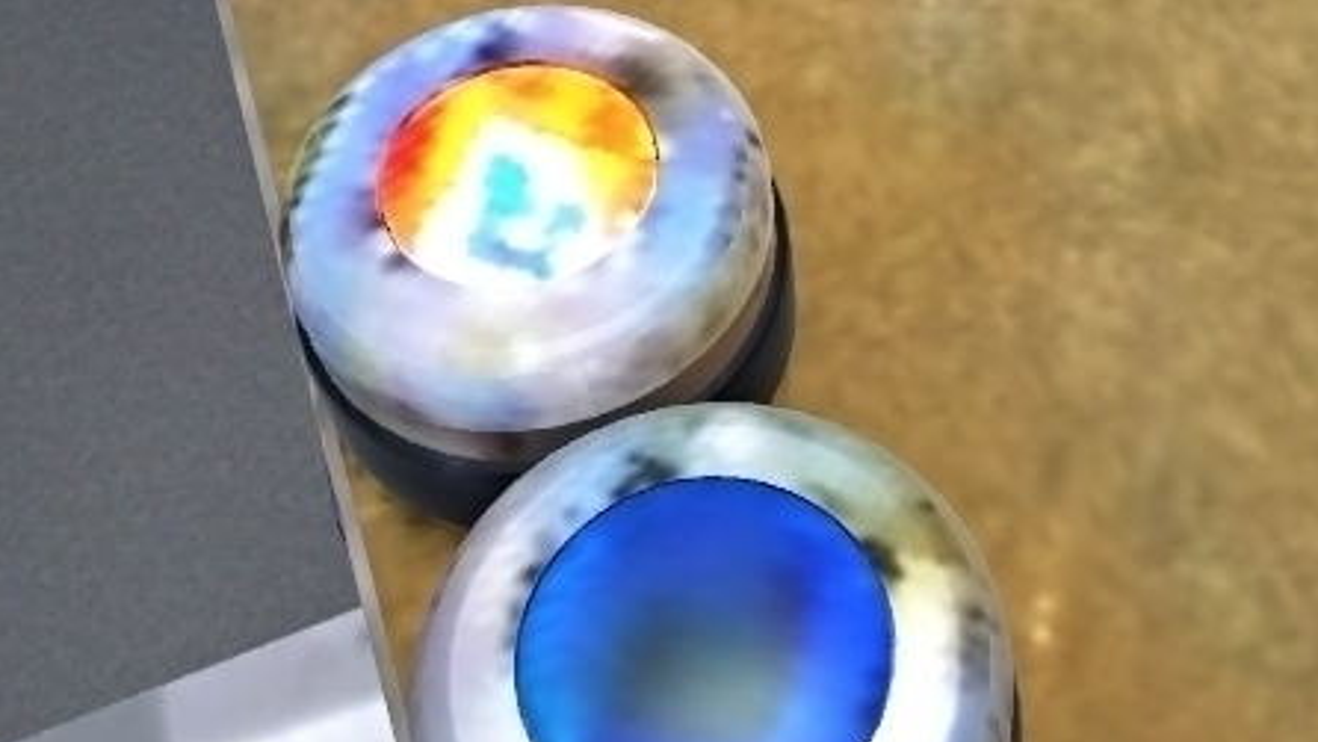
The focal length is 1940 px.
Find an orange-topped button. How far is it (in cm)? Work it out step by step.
Location: (701, 282)
Opposite edges: (298, 342), (765, 148)
Apparent span = √((765 − 298)² + (342 − 148)²) = 506 px
Physical span ≈ 6.7 cm
Depth = focal length × physical span / apparent span = 1940 × 6.7 / 506 = 25.7 cm
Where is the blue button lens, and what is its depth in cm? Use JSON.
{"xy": [651, 654], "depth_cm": 21.6}
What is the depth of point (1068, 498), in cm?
27.3
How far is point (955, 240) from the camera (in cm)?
30.0
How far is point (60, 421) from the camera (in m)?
1.71
